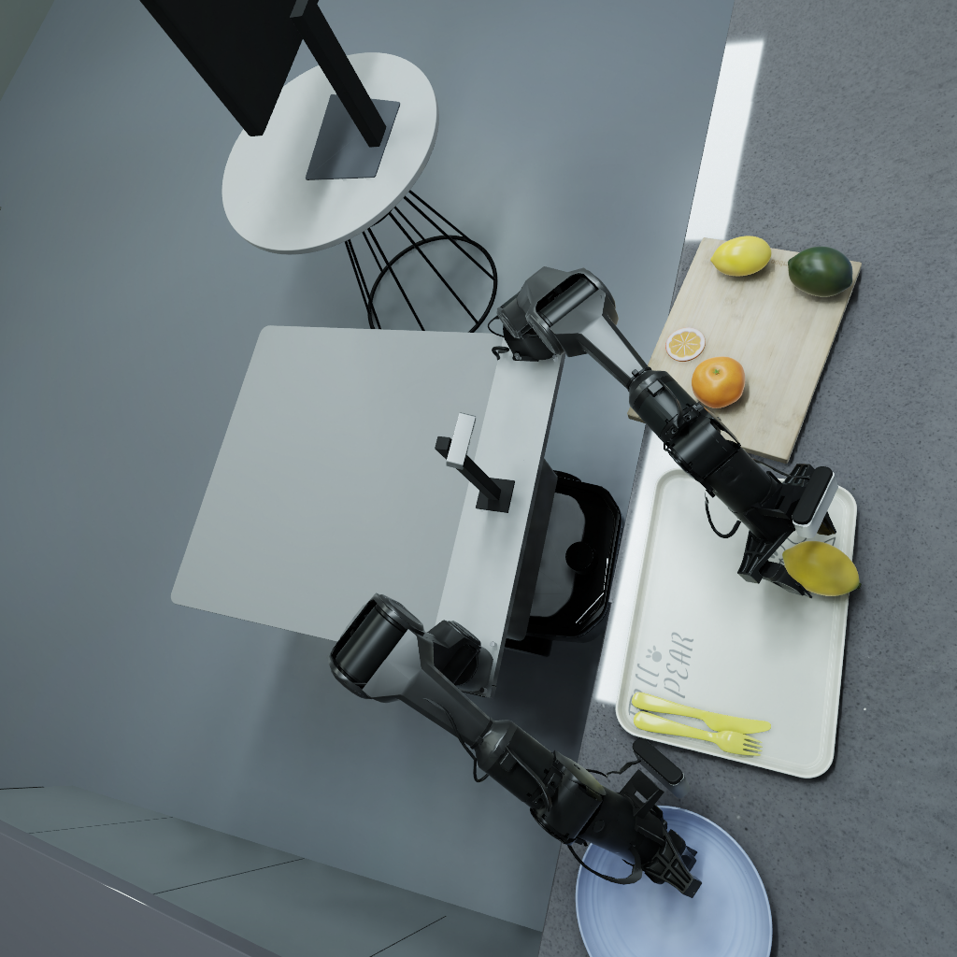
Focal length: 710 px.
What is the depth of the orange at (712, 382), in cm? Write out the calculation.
Actual span ≈ 7.0 cm
Edges: (691, 382), (744, 382)
Apparent span = 744 - 691 = 53 px
Distance from the camera = focal length · actual span / apparent span = 710 · 7.0 / 53 = 93.8 cm
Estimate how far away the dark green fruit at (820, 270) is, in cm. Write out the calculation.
Actual span ≈ 6.8 cm
Edges: (820, 246), (820, 296)
Apparent span = 296 - 246 = 50 px
Distance from the camera = focal length · actual span / apparent span = 710 · 6.8 / 50 = 96.6 cm
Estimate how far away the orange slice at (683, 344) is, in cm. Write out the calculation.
Actual span ≈ 5.8 cm
Edges: (671, 357), (699, 330)
Apparent span = √((699 - 671)² + (357 - 330)²) = 39 px
Distance from the camera = focal length · actual span / apparent span = 710 · 5.8 / 39 = 105.6 cm
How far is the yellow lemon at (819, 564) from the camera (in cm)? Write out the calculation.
Actual span ≈ 7.0 cm
Edges: (812, 541), (830, 596)
Apparent span = √((830 - 812)² + (596 - 541)²) = 58 px
Distance from the camera = focal length · actual span / apparent span = 710 · 7.0 / 58 = 85.7 cm
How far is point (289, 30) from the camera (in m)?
1.390
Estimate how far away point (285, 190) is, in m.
1.744
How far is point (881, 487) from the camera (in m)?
0.934
